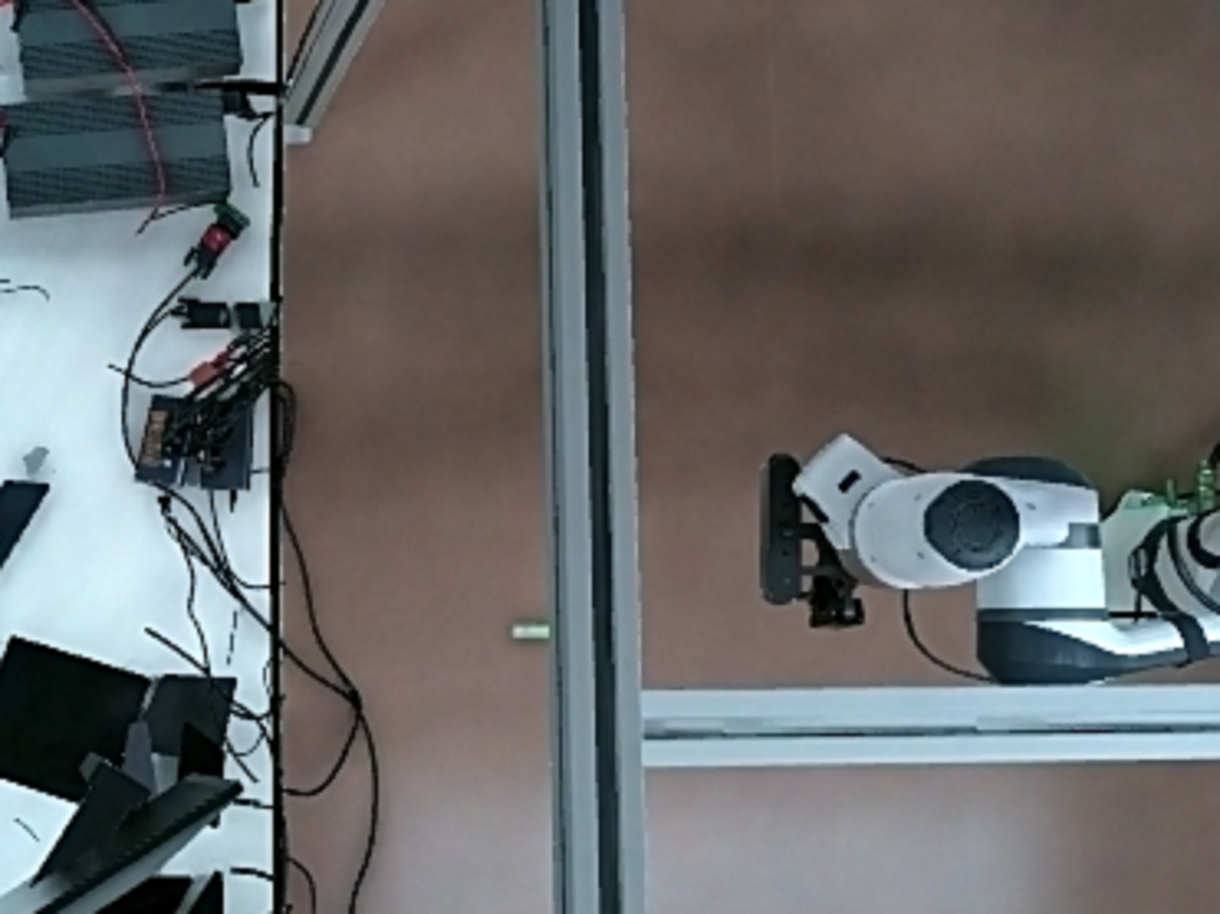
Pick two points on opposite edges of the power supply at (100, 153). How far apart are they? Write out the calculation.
Physical size ≈ 24.0 cm
Edge pixels: (3, 162), (226, 143)
Size in pixels = sqrt((226 - 3)^2 + (162 - 143)^2) = 224 px
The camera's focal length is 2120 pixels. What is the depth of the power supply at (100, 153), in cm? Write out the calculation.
Distance = focal length * physical size / size in pixels = 2120 * 24.0 / 224 = 227.1 cm
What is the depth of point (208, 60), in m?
2.341
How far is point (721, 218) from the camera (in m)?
2.466
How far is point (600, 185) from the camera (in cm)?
115.2
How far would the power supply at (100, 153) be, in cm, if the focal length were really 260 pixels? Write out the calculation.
Distance = focal length * physical size / size in pixels = 260 * 24.0 / 224 = 27.9 cm
